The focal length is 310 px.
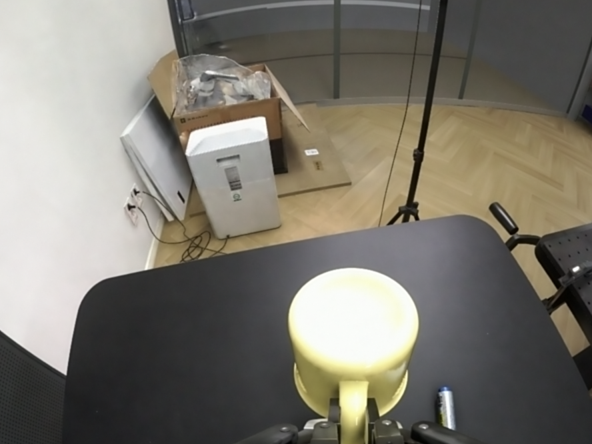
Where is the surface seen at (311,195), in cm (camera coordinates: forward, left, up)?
(171.0, -8.1, 14.8)

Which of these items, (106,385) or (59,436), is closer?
(106,385)

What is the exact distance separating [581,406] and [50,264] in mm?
1228

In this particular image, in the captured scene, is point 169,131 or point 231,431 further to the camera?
point 169,131

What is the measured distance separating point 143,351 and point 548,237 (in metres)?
0.662

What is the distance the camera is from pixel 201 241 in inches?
60.66

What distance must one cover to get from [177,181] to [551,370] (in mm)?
1810

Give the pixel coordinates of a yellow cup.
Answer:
(361, 316)

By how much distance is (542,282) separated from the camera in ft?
3.732

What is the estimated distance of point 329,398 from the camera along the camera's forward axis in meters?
0.186

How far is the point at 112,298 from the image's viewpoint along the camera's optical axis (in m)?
0.416

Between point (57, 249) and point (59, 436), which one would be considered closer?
point (59, 436)

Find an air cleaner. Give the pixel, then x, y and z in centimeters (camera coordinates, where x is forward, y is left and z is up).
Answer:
(251, 193), at (137.3, 19.7, 12.6)

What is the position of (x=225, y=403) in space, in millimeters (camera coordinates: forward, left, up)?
(297, 84, -195)

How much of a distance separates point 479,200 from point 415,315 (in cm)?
171.8

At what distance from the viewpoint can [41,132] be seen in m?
0.738

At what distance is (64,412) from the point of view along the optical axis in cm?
28.7

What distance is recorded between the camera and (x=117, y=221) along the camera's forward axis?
1.205 meters

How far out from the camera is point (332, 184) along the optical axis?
5.656ft
